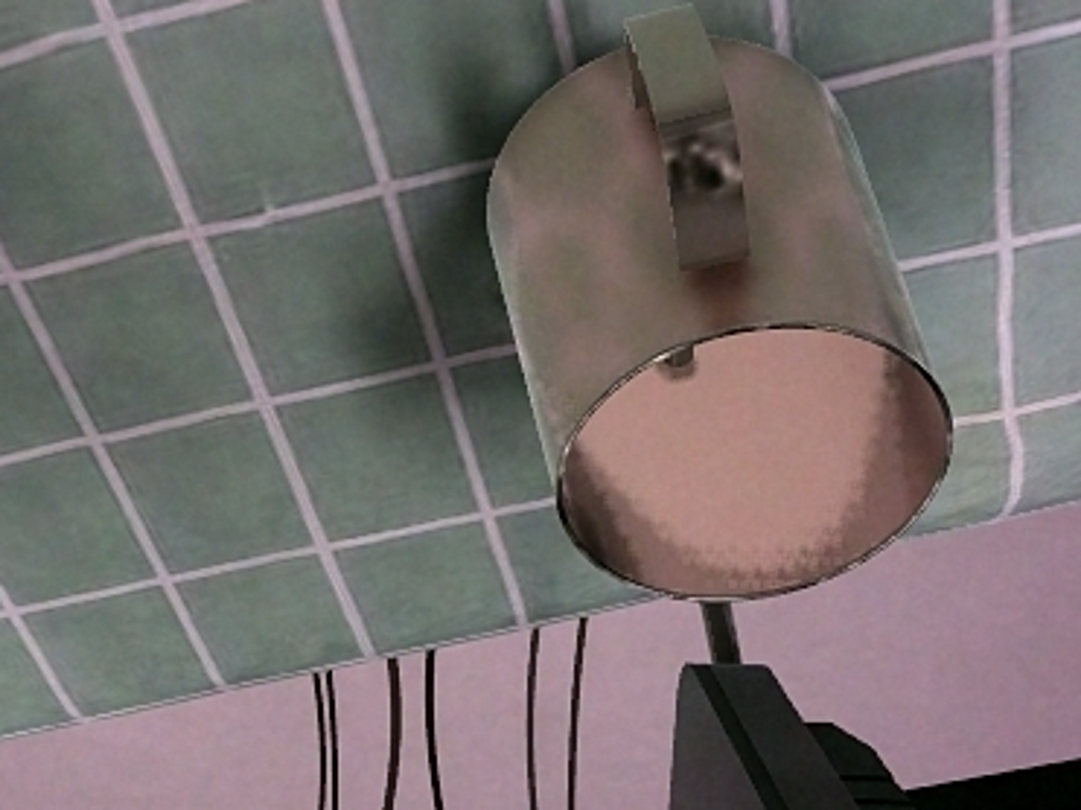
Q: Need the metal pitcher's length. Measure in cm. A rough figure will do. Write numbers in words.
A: Ten centimetres.
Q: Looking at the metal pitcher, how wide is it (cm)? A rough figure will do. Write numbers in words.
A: Six centimetres.
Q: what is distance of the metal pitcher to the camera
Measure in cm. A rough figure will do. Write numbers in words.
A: Thirty-five centimetres.
